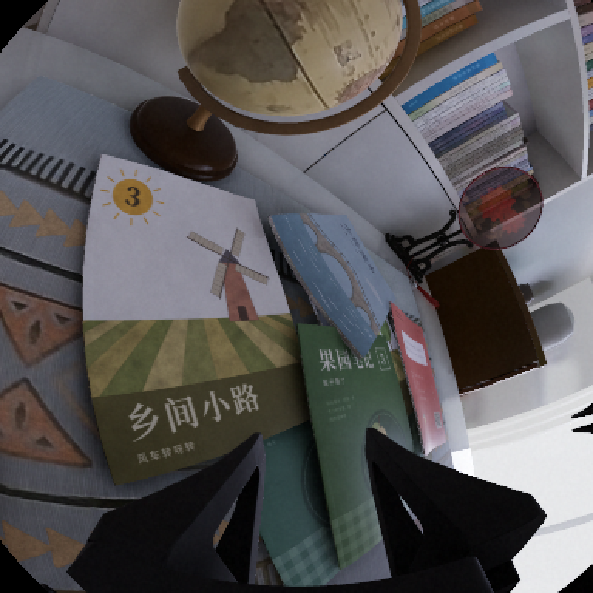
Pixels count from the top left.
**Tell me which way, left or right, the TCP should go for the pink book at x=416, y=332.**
Right

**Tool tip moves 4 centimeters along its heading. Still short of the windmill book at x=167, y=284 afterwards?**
Yes

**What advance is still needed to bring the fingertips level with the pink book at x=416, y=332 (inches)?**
About 14 inches

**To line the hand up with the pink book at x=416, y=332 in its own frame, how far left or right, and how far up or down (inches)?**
Right: 8 inches / down: 3 inches

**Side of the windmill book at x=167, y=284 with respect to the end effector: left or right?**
Left

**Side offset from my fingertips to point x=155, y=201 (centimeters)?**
Left: 12 centimeters

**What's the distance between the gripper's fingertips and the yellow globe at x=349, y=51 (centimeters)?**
About 23 centimeters

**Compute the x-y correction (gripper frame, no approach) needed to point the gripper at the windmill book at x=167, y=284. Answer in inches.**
Left: 4 inches / up: 2 inches

